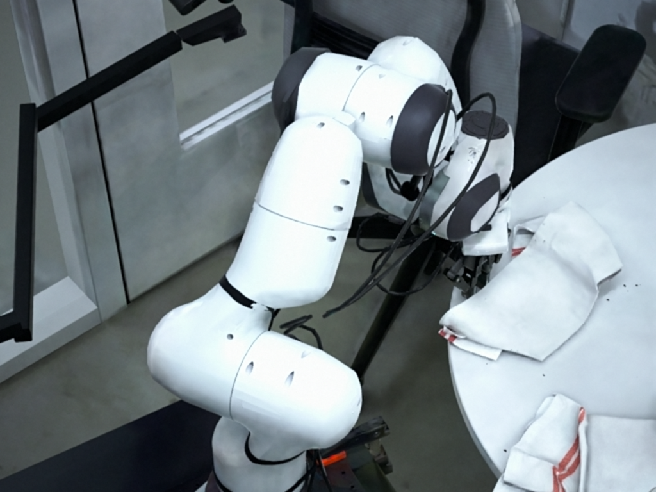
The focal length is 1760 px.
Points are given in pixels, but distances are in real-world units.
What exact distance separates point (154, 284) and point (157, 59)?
3.707 feet

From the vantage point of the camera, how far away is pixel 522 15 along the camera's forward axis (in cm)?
386.9

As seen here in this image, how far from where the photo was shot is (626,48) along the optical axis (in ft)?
9.874

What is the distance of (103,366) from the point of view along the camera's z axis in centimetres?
349.6

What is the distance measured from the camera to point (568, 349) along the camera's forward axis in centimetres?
255.5

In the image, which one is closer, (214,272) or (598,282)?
(598,282)

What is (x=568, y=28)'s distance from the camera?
3.677 m

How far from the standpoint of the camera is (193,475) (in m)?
2.350

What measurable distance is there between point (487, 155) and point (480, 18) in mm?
457

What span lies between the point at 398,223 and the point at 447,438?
95.6 cm

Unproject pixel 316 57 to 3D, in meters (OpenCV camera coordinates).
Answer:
(-0.013, -0.214, 2.001)

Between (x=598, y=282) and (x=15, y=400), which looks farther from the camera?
(x=15, y=400)

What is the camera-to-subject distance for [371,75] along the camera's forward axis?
6.459 ft

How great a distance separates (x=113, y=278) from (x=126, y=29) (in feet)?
1.983

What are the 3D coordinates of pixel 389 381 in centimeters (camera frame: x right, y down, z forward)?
(12.0, 26.6, 344.9)

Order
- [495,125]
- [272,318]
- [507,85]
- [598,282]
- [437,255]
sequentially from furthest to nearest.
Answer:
[437,255] > [507,85] > [598,282] > [495,125] > [272,318]

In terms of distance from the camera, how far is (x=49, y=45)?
3.010m
